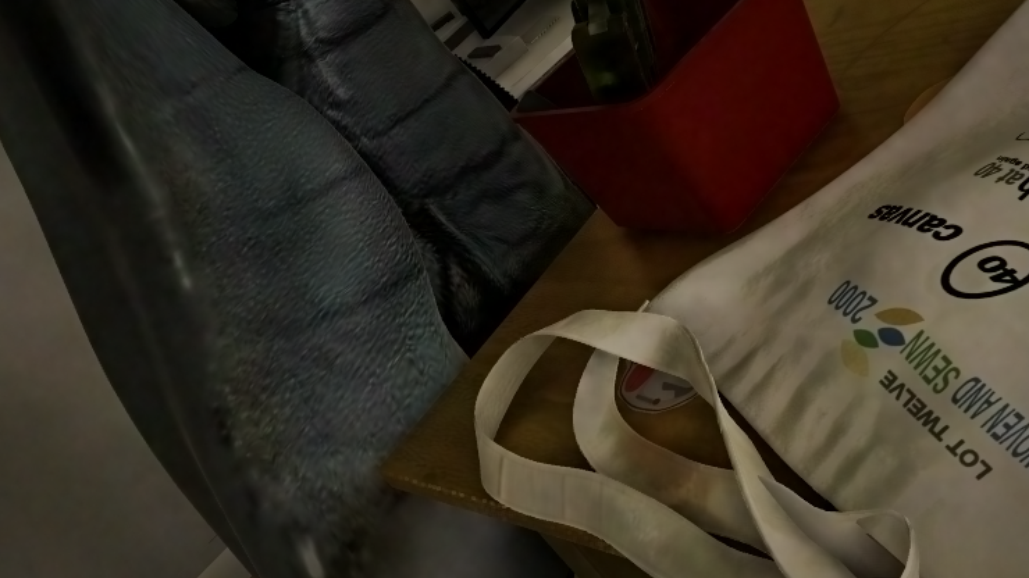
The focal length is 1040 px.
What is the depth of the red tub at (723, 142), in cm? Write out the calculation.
Real size ≈ 15.9 cm
Edge pixels: (592, 198), (802, 0)
Size in pixels = √((802 − 592)² + (198 − 0)²) = 289 px
Depth = focal length × real size ÷ size in pixels = 1040 × 15.9 ÷ 289 = 57.2 cm
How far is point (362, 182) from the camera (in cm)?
58.2
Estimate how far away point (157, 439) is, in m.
0.635
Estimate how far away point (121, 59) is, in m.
0.538
